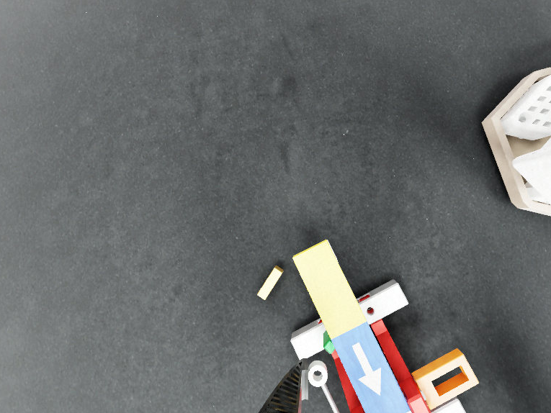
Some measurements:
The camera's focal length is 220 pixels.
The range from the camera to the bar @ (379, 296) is 6.7 in.
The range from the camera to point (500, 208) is 6.2 in.
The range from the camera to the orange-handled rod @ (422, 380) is 5.5 in.
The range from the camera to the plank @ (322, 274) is 5.8 in.
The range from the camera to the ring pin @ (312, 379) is 6.1 in.
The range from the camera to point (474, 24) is 6.2 in.
